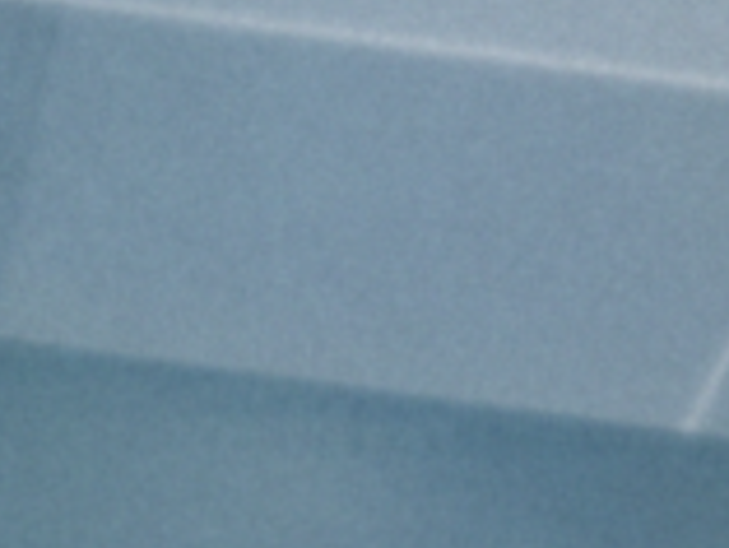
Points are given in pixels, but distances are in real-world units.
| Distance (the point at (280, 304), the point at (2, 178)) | 1.7 centimeters. |
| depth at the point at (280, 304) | 12.0 centimeters. |
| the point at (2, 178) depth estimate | 12.2 centimeters. |
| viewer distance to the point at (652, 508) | 11.7 centimeters. |
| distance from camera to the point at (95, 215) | 12.1 centimeters. |
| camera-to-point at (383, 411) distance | 11.8 centimeters. |
